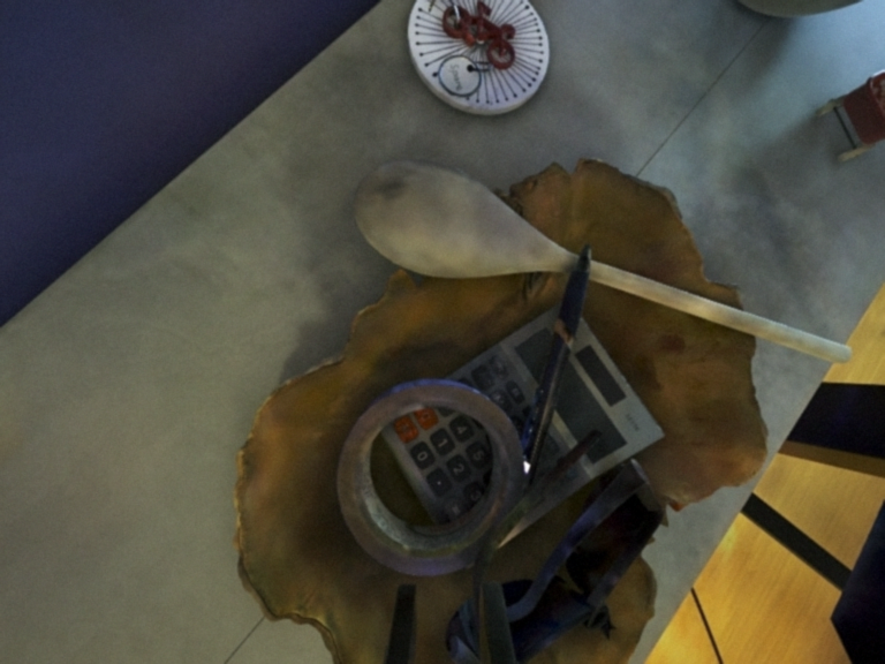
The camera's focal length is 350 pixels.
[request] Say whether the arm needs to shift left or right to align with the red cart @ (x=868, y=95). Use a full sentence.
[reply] For alignment with the red cart, the direction of travel is right.
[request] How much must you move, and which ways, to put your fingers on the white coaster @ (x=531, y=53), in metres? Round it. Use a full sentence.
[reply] For the tool tip to get to the white coaster, move it 0.06 m right, 0.28 m up and 0.16 m forward.
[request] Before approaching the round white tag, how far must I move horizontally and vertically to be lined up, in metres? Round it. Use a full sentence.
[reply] The gripper is lined up with the round white tag once it moves 0.01 m right and 0.26 m up.
